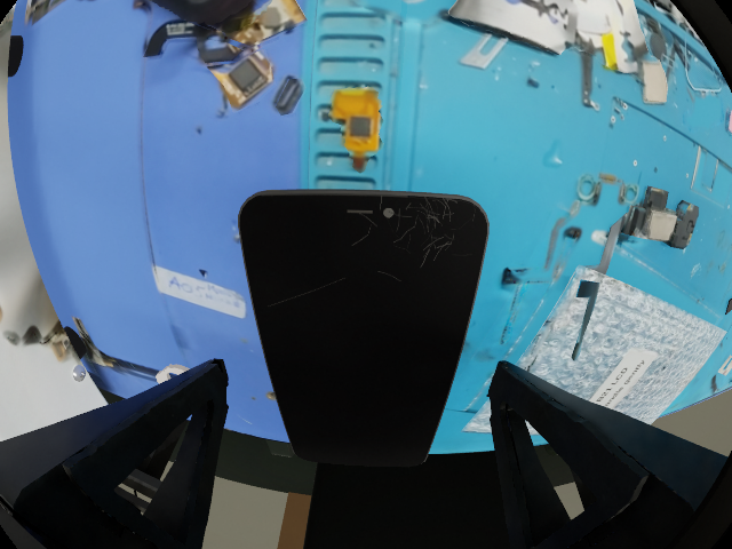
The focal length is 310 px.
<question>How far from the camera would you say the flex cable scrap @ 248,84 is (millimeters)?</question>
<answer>66 millimeters</answer>
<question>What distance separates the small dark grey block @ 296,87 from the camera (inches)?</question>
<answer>2.6 inches</answer>
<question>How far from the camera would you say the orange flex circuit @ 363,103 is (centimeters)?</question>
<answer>6.7 centimeters</answer>
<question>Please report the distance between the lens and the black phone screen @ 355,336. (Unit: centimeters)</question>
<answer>9.9 centimeters</answer>
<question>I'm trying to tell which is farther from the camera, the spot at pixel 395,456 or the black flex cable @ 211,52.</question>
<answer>the spot at pixel 395,456</answer>
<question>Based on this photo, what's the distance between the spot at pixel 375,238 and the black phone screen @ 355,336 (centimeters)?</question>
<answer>3.5 centimeters</answer>
